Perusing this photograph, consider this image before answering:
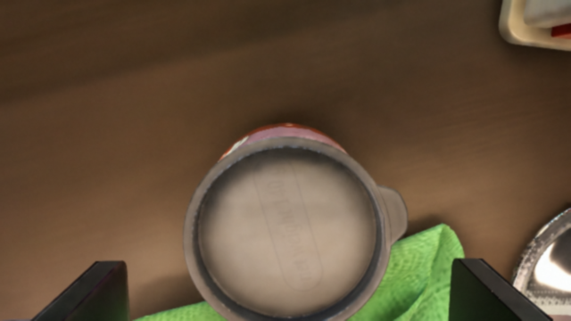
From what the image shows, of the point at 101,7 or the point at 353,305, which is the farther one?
the point at 101,7

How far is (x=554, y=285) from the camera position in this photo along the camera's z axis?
0.677ft

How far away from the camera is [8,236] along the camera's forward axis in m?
0.20

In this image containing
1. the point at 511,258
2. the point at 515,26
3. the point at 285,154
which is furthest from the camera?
the point at 511,258

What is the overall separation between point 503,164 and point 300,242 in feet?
0.34

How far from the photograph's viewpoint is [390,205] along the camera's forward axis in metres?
0.14

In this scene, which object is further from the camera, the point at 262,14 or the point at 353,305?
the point at 262,14

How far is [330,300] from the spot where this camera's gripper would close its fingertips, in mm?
28

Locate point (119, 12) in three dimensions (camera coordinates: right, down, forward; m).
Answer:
(-0.067, -0.059, 0.189)

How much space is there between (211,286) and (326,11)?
0.379 feet

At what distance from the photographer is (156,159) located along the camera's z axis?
0.20 metres

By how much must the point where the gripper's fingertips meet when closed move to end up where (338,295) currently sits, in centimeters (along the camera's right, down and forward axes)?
(1.7, 1.1, 2.0)

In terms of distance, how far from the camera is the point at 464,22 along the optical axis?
19.1cm

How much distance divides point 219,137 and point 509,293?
12.9 centimetres

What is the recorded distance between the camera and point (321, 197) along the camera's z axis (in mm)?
152

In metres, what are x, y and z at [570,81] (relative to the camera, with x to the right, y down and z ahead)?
(0.118, -0.033, 0.195)

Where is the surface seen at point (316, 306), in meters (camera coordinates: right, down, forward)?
(0.010, 0.049, 0.158)

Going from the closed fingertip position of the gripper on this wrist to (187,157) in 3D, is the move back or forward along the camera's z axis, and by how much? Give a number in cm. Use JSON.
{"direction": "forward", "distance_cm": 6.1}

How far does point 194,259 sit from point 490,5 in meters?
0.15

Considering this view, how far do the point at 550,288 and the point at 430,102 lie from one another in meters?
0.10

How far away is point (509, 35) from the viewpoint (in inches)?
7.25

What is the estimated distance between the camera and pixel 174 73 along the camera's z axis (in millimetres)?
193

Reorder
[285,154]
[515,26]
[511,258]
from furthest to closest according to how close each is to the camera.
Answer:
[511,258] → [515,26] → [285,154]

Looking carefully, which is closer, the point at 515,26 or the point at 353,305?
the point at 353,305

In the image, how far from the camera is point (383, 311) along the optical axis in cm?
19.6

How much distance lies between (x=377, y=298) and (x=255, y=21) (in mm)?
125

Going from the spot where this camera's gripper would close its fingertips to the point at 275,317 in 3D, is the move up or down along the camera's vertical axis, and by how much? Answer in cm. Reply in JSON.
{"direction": "down", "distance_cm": 1.9}
